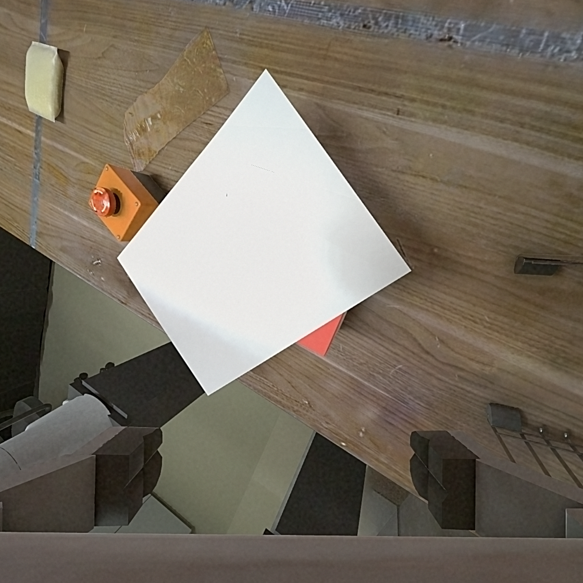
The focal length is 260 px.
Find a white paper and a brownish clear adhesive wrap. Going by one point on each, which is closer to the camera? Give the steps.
White paper: at (267, 312), depth ≈ 27.8 cm
Brownish clear adhesive wrap: at (192, 94), depth ≈ 35.2 cm
Comparison: 27.8 < 35.2
Answer: white paper
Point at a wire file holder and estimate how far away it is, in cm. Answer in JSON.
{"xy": [503, 420], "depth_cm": 27.3}
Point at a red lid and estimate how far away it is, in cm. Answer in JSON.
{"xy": [317, 339], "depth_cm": 26.5}
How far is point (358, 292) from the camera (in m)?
0.24
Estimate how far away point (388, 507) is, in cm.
132.8
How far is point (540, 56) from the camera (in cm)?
22.7
